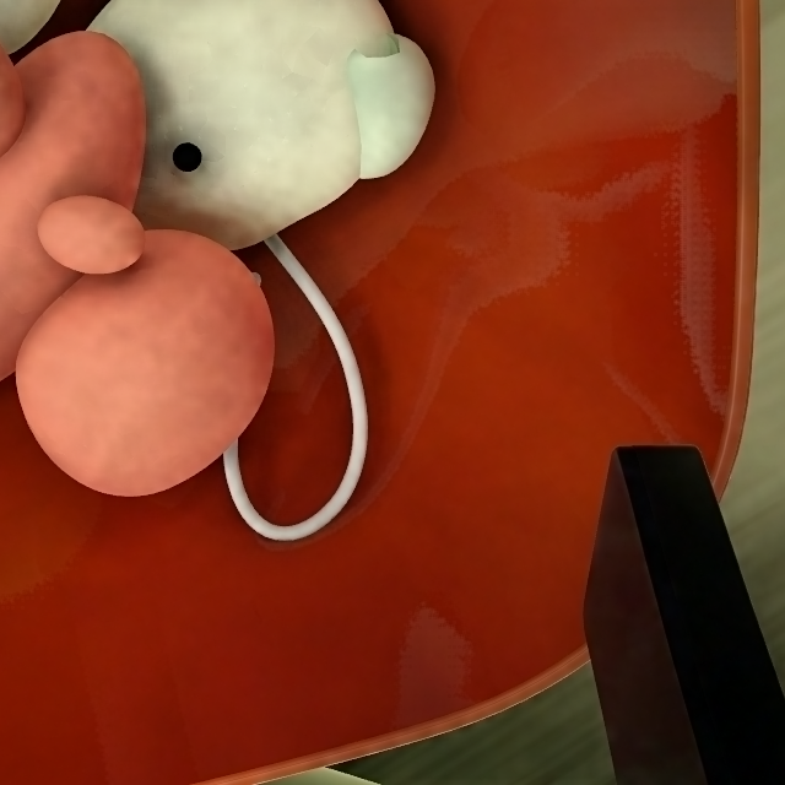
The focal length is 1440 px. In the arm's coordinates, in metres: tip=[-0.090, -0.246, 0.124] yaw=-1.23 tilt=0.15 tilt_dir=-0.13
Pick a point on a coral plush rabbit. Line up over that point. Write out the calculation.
Coral plush rabbit: pixel (7, 201)
Spot straight below the gripper: (225, 192)
Error right in the picture ≈ -0.026 m
Error up in the picture ≈ 0.006 m
Picture right, in the arm's axes = (cos(yaw), sin(yaw)) = (cos(-1.23), sin(-1.23)) = (0.334, -0.942)
Picture up, in the arm's axes = (-sin(yaw), cos(yaw)) = (0.942, 0.334)
Move = error right × picture right + error up × picture up = -0.026 × (0.334, -0.942) + 0.006 × (0.942, 0.334) = (-0.003, 0.026) m
New position = tip + move = (-0.090, -0.246) + (-0.003, 0.026) = (-0.093, -0.220) m
Length of the move = √((-0.003)² + 0.026²) = 0.026 m
Lined up already (within 0.02 m)? 0.026 ≥ 0.02, so no
